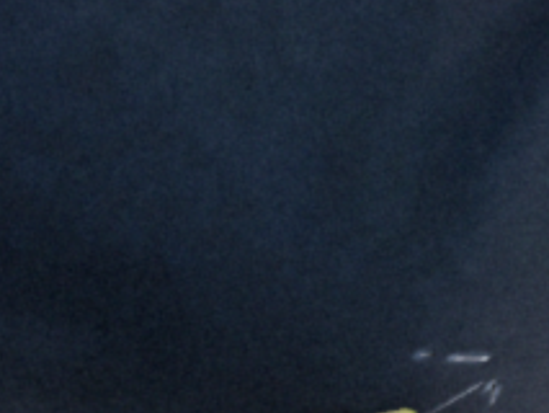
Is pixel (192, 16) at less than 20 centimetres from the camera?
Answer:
yep
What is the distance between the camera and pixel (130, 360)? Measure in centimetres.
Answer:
approx. 16.1 centimetres
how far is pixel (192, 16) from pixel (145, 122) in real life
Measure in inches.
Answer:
approx. 0.9 inches
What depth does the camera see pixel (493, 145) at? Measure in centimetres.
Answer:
approx. 13.2 centimetres
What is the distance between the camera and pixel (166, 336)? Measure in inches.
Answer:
approx. 6.2 inches
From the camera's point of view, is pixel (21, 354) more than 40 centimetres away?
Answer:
nope
